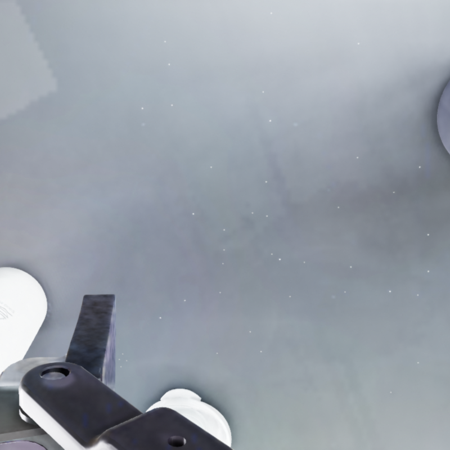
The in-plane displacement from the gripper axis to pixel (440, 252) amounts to 7.4 inches to the right and 4.3 inches down.
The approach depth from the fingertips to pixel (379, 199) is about 14.5 inches.
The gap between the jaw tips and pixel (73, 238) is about 17.4 inches.
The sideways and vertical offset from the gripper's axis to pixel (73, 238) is 4.4 inches to the left and 4.5 inches down.
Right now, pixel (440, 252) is 16.6 inches from the gripper tips.
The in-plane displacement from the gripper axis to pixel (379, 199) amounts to 5.4 inches to the right and 2.7 inches down.
